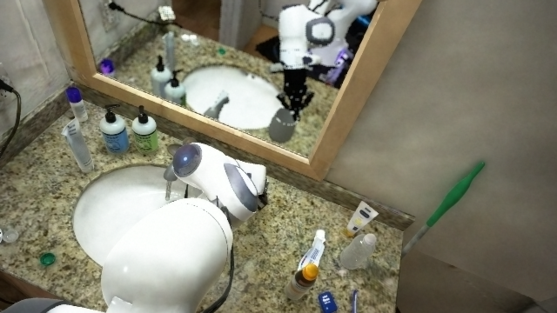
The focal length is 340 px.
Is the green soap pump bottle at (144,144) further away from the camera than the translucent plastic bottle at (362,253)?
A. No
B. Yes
B.

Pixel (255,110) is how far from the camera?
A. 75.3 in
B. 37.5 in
B.

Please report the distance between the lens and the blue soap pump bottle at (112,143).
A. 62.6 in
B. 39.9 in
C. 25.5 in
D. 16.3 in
B.

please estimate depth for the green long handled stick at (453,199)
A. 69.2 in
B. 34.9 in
B.

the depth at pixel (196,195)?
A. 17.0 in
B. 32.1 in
B.

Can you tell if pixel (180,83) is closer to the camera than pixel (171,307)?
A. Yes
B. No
B.

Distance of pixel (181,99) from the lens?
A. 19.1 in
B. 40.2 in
B.

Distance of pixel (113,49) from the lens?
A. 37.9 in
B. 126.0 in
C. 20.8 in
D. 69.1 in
A.

